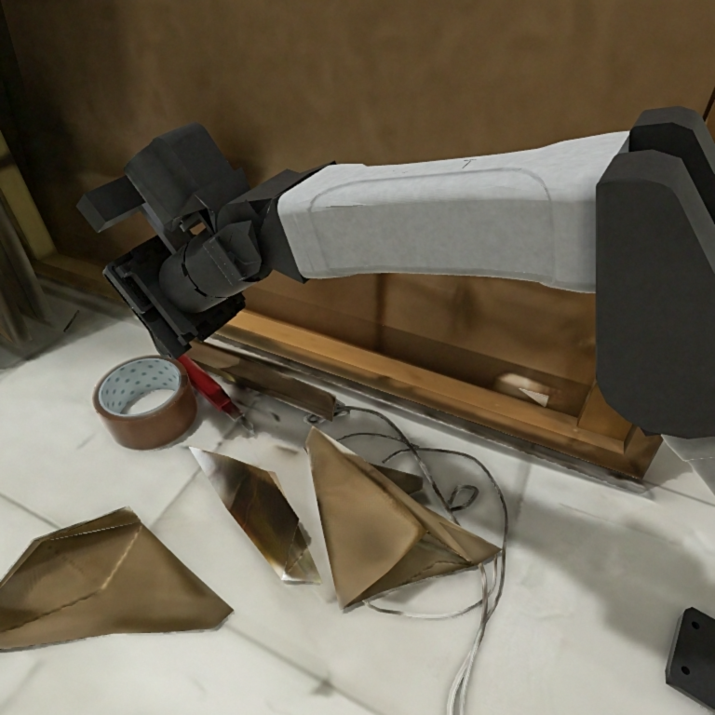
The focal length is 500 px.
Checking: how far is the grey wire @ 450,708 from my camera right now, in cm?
Estimated at 37.4 cm.

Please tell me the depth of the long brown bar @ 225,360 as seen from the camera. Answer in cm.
It's about 62.5 cm away.

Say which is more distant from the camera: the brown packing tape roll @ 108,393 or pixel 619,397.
That's the brown packing tape roll @ 108,393.

